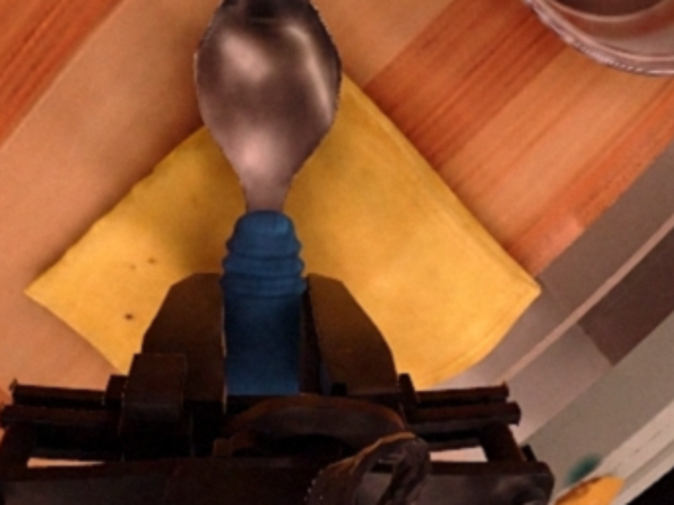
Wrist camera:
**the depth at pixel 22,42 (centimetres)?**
14.2 cm.

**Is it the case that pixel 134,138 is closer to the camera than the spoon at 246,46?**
No.

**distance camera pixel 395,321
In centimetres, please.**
17.7 cm.

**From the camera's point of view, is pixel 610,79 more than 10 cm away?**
Yes.

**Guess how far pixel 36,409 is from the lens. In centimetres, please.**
10.8 cm.

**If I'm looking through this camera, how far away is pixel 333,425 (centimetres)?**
10.2 cm.

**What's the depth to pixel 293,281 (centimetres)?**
14.2 cm.

